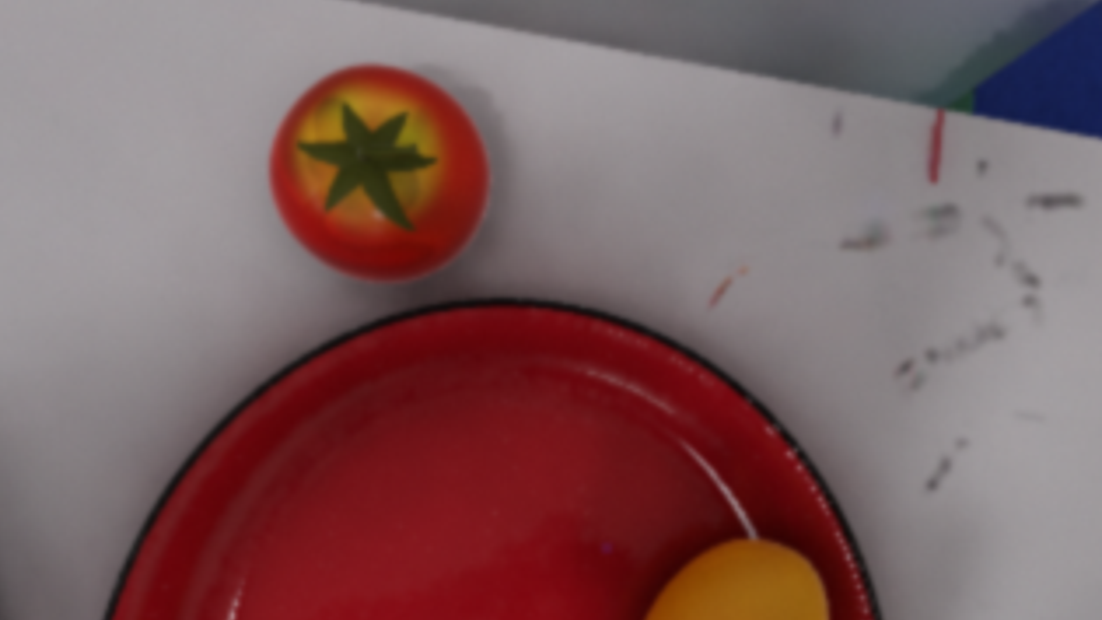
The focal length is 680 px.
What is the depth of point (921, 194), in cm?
27.6
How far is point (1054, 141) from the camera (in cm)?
28.3
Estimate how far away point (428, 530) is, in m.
0.24
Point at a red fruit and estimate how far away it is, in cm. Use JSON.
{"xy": [355, 169], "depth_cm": 21.0}
